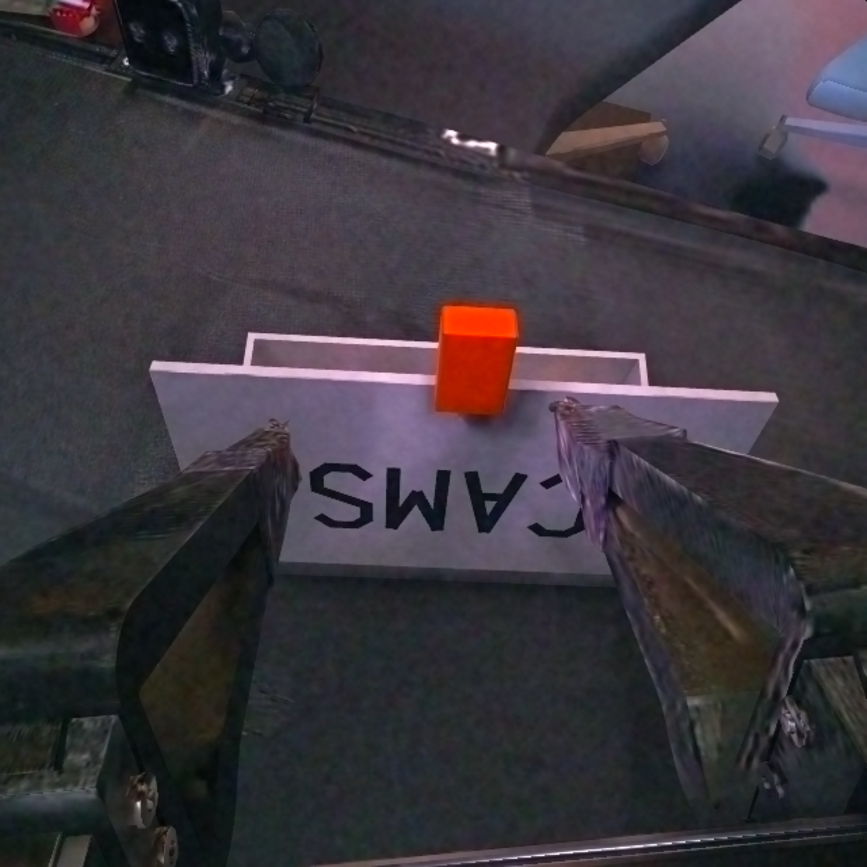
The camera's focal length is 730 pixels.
I need to move sideways to line up with pixel x=530, y=787, and the move is 3.9 cm right.
With the gripper as reference, pixel x=335, y=552 sits to the left.
The side-to-side move that centers the gripper on pixel x=217, y=275 is 8.8 cm left.
The gripper's remaining advance to be level with pixel x=335, y=552 is 5.7 cm.
Only counting the approach direction, pixel x=217, y=275 is forward of the fingertip plane by 21.2 cm.
Ignoring sideways offset, pixel x=530, y=787 is ahead of the fingertips along the tool axis by 1.2 cm.
